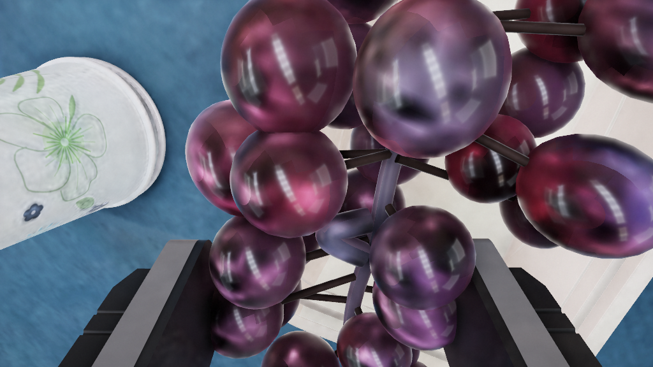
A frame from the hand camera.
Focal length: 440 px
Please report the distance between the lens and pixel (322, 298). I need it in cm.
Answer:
It's about 9.4 centimetres away.
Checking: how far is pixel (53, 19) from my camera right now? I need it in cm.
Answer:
It's roughly 20.2 centimetres from the lens.
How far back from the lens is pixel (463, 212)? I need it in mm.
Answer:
Roughly 193 millimetres.
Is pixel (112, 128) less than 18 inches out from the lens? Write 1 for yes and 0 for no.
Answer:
1
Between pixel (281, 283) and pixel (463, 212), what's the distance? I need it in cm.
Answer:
Approximately 14.1 centimetres.
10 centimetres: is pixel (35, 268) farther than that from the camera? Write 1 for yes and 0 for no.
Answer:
1
